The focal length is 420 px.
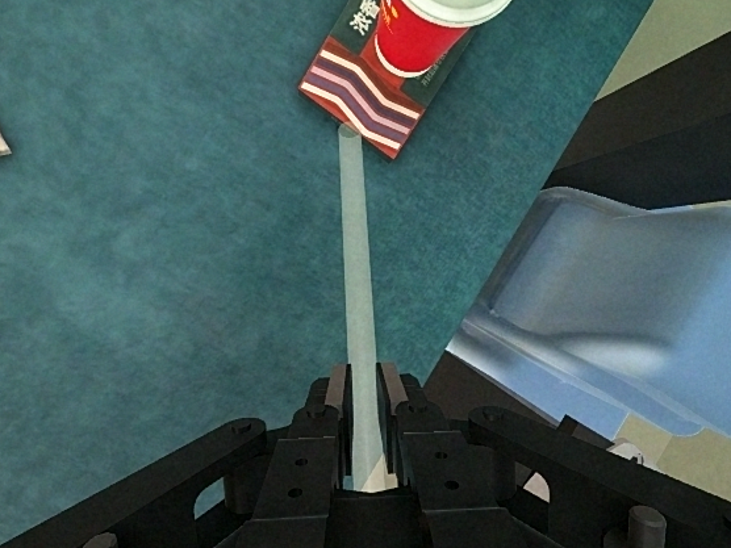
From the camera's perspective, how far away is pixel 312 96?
343mm

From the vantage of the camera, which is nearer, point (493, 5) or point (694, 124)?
point (493, 5)

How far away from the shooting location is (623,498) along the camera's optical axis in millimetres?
74

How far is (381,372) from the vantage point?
0.139 m

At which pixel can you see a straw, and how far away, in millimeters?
(360, 288), 166 millimeters

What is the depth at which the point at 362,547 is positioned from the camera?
6.5 centimetres

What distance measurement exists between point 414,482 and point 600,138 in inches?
27.82

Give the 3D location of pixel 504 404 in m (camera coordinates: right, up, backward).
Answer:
(0.163, -0.154, -0.490)

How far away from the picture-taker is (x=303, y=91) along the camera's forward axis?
0.342m

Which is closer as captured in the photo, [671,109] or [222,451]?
[222,451]

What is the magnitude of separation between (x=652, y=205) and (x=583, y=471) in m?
0.716

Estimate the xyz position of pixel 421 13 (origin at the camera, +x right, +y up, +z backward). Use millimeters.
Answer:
(31, 147, -240)

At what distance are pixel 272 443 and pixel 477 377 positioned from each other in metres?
0.511

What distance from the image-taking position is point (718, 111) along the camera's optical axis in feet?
1.459

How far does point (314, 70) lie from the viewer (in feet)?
1.123

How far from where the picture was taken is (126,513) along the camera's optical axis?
7.3 centimetres

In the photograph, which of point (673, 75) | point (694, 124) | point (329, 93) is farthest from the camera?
point (673, 75)
